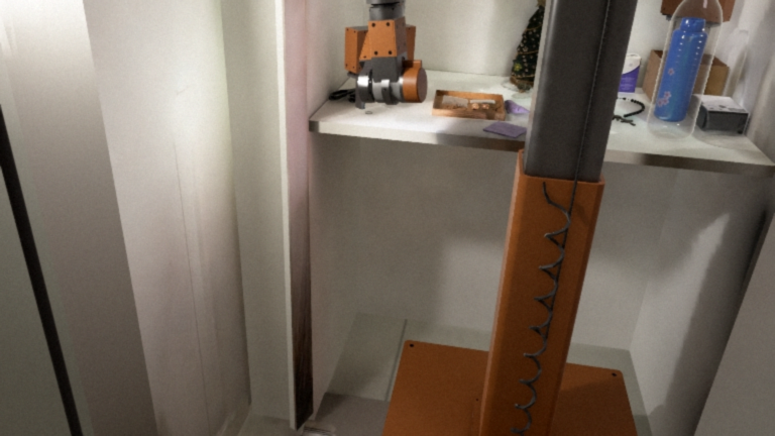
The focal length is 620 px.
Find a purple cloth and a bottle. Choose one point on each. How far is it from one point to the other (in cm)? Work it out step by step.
Purple cloth: pixel (508, 127), depth ≈ 132.0 cm
Bottle: pixel (678, 105), depth ≈ 125.3 cm
Difference across the image ≈ 33.5 cm
Depth difference = 132.0 − 125.3 = 6.7 cm
Total distance = √(difference across the image² + depth difference²) = √(33.5² + 6.7²) = 34.2 cm
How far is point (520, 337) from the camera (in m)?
1.17
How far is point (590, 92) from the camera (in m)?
0.95
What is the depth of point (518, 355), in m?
1.19
